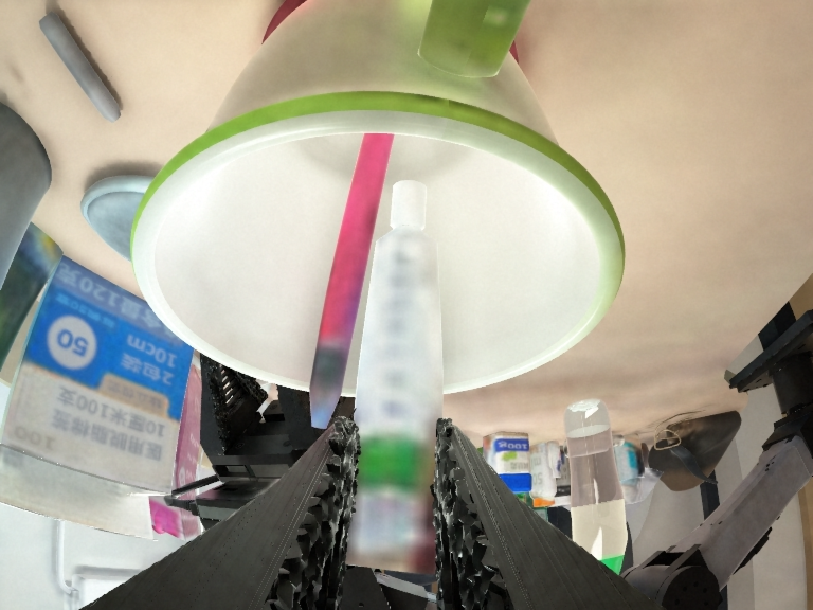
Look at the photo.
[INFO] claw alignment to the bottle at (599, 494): 21 centimeters right, then 28 centimeters down
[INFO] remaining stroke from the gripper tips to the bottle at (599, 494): 19 centimeters
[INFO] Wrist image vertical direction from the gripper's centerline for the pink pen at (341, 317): up
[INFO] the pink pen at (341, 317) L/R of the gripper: left
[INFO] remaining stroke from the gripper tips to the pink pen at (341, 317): 3 centimeters
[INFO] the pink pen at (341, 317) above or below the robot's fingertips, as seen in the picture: above
